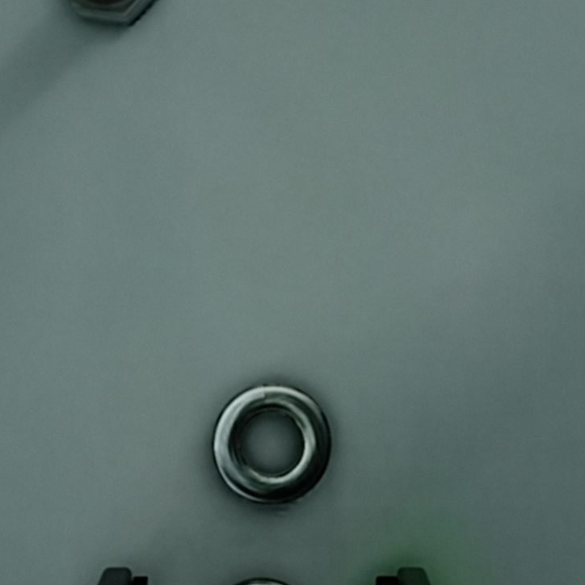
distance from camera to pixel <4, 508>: 15.1 cm.
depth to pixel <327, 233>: 15.3 cm.
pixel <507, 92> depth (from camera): 15.4 cm.
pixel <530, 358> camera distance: 15.3 cm.
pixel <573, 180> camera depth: 15.4 cm.
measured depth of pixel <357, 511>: 15.2 cm.
